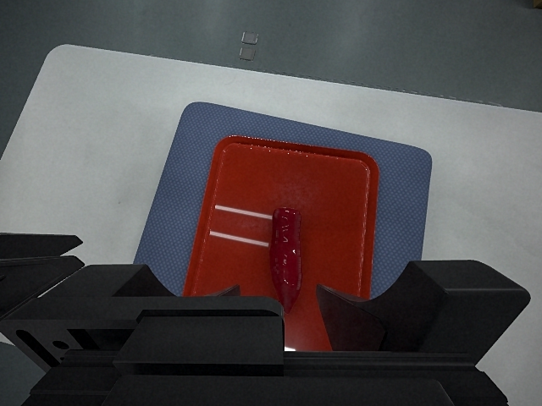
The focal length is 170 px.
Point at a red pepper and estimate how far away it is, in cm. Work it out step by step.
Location: (289, 292)
Endpoints: (284, 207), (287, 314)
Size in the image = √((287 - 284)² + (314 - 207)²) = 107 px
True size ≈ 12.9 cm
Distance from the camera = focal length · true size / size in the image = 170 · 12.9 / 107 = 20.5 cm
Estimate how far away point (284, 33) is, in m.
1.236
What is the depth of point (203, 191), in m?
0.280
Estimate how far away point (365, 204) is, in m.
0.238
